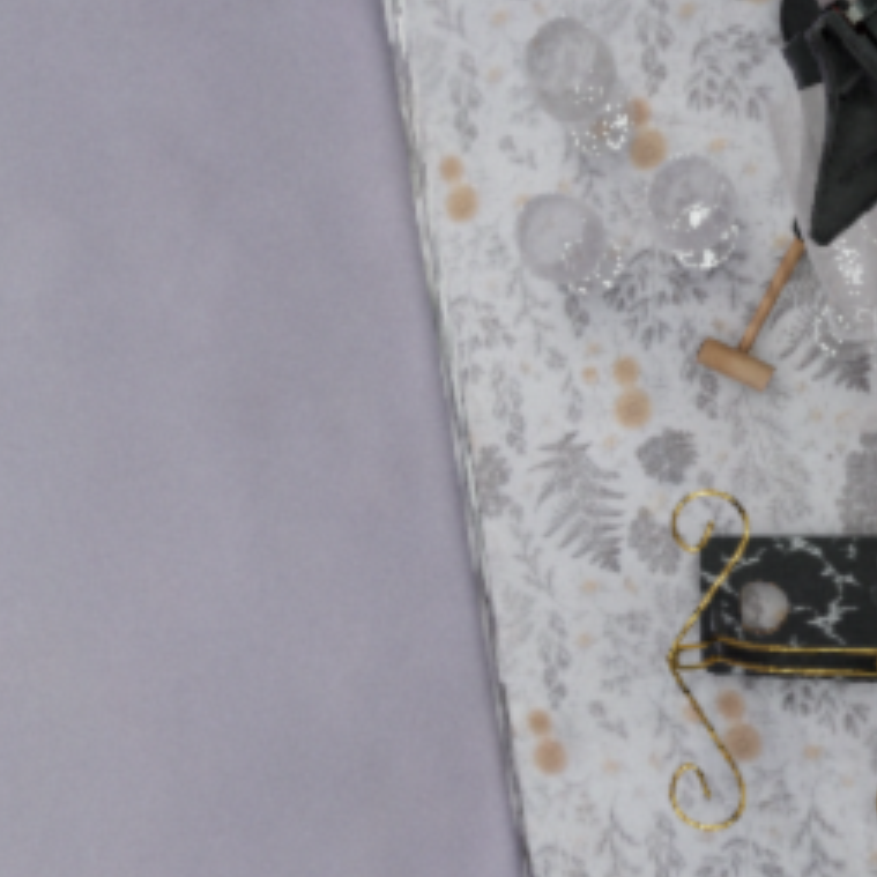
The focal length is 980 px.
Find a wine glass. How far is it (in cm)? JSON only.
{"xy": [604, 116], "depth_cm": 99.6}
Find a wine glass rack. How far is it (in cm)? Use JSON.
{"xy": [840, 573], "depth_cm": 94.2}
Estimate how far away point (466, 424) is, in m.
1.10
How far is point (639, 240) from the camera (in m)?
1.01
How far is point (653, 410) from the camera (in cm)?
101.3
